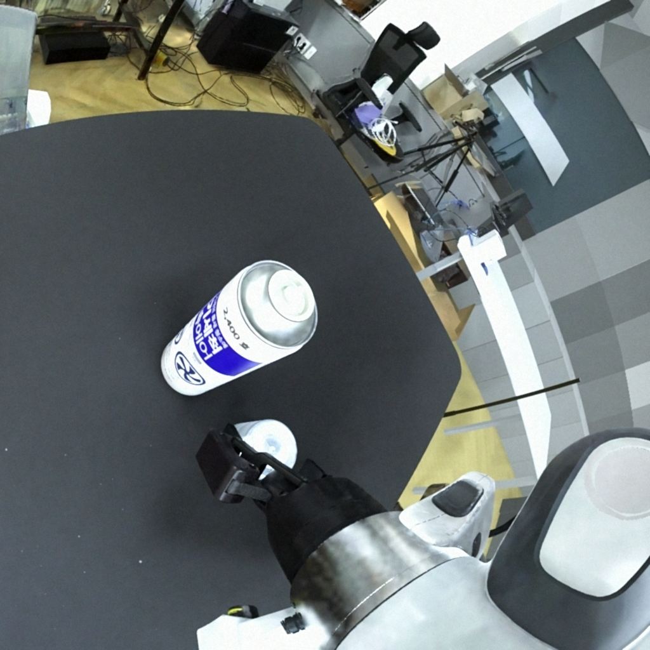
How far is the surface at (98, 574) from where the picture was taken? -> approximately 17.7 centimetres
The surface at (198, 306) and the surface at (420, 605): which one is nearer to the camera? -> the surface at (420, 605)
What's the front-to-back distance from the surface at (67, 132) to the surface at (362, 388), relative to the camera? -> approximately 19.8 centimetres
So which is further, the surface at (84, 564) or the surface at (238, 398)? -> the surface at (238, 398)
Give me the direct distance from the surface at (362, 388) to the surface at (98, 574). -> approximately 40.1 centimetres
